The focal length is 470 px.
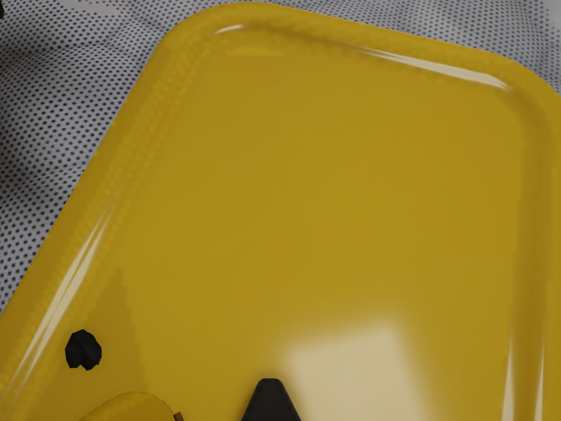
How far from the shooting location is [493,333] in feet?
0.397

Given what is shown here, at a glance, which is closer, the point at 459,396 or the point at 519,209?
the point at 459,396

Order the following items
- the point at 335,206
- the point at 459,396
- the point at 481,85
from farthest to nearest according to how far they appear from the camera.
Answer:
the point at 481,85, the point at 335,206, the point at 459,396

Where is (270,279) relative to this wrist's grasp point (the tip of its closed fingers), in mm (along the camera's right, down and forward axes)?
(0, -24, 20)

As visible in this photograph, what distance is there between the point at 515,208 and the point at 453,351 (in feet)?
0.156

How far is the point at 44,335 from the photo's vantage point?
0.117 meters

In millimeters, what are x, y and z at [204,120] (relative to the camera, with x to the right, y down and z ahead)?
(-24, -28, 150)

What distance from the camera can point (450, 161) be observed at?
145 mm

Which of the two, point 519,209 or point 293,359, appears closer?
point 293,359

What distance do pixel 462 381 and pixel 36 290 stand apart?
4.28 inches

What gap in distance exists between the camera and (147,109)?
149mm

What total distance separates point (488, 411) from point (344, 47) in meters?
0.119

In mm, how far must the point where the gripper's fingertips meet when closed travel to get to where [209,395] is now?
16

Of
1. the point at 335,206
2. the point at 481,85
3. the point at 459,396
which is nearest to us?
the point at 459,396

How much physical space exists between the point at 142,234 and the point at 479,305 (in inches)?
3.64

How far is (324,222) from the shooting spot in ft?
0.441

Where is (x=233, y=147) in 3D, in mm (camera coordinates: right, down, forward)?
(-14, -19, 145)

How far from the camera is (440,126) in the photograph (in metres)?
0.151

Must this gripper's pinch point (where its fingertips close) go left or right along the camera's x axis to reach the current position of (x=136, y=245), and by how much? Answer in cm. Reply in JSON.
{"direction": "left", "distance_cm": 3.7}

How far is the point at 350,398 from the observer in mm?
113

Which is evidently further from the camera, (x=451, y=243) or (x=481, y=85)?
(x=481, y=85)

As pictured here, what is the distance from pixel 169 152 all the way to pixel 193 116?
1.5cm

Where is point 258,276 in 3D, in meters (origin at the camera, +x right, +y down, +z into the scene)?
(-0.006, 0.018, 0.127)

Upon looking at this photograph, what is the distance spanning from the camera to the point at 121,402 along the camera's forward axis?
0.111 meters

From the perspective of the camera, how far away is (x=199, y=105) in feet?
0.500
